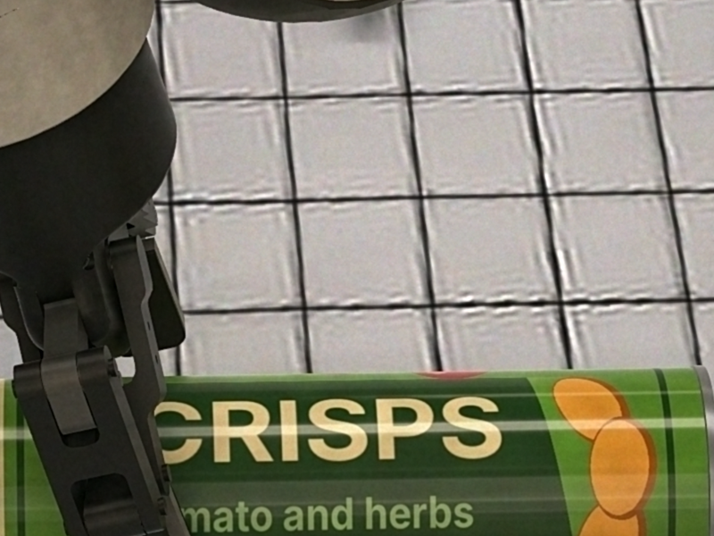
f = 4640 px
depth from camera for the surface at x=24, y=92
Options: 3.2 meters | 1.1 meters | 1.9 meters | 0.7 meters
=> 1.1 meters
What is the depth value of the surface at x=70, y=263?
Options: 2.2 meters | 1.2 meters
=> 1.2 meters
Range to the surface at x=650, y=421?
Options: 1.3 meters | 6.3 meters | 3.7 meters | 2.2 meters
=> 1.3 meters
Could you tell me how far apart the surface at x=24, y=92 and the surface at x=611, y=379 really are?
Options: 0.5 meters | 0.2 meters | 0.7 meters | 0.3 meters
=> 0.2 meters
